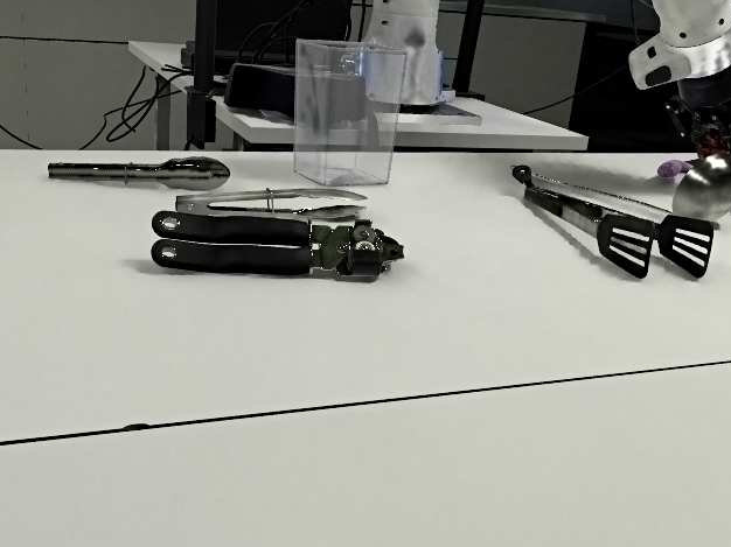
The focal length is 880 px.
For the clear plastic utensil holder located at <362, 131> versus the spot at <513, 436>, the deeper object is the clear plastic utensil holder located at <362, 131>.
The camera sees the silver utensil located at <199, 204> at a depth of 0.883 m.
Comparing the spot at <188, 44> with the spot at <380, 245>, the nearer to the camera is the spot at <380, 245>.
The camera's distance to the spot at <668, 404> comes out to 0.567 m.
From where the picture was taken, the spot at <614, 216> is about 0.856 m away.
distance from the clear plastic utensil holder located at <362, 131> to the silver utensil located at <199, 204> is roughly 0.261 m
